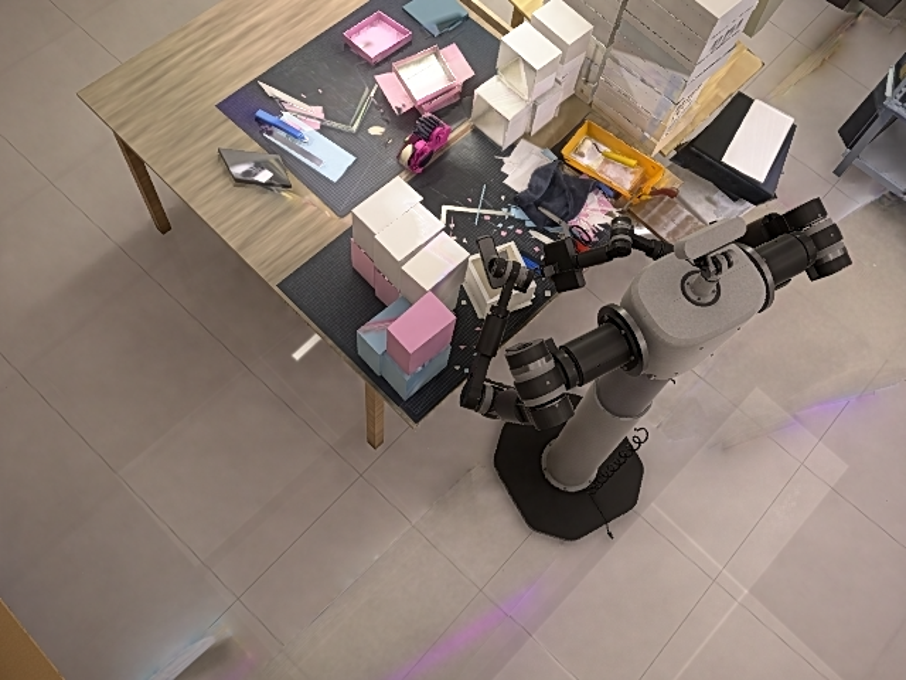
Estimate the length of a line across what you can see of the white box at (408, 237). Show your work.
True size ≈ 21.7 cm
Edge pixels: (380, 270), (430, 212)
Size in pixels = √((430 - 380)² + (270 - 212)²) = 77 px
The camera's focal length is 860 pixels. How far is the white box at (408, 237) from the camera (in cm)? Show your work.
Depth = focal length · true size / size in pixels = 860 · 21.7 / 77 = 242.4 cm
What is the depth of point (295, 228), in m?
2.662
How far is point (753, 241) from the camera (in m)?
2.271
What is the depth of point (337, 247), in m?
2.646
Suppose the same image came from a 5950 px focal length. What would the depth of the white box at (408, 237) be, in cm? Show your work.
Depth = focal length · true size / size in pixels = 5950 · 21.7 / 77 = 1676.8 cm
